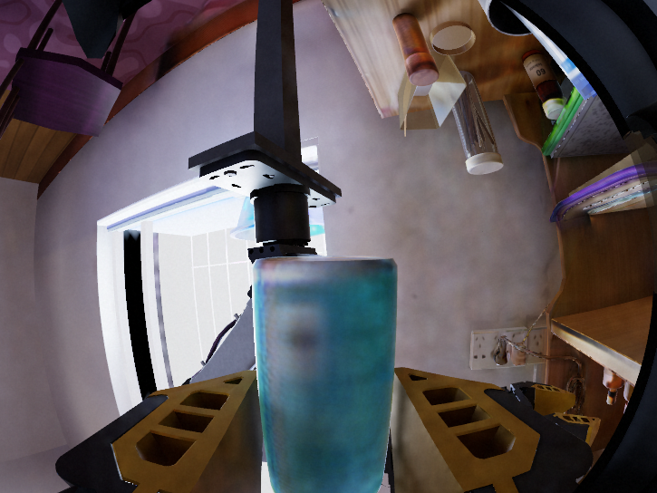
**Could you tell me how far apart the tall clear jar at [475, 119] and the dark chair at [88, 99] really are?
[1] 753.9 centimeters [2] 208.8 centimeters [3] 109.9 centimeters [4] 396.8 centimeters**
[3]

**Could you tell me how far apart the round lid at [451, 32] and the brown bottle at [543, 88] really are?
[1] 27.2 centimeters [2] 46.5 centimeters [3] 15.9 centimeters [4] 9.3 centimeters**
[3]

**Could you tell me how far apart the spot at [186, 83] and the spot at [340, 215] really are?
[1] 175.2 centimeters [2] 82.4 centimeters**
[2]

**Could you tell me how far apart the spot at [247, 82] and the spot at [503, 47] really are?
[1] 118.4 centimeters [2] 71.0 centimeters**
[2]

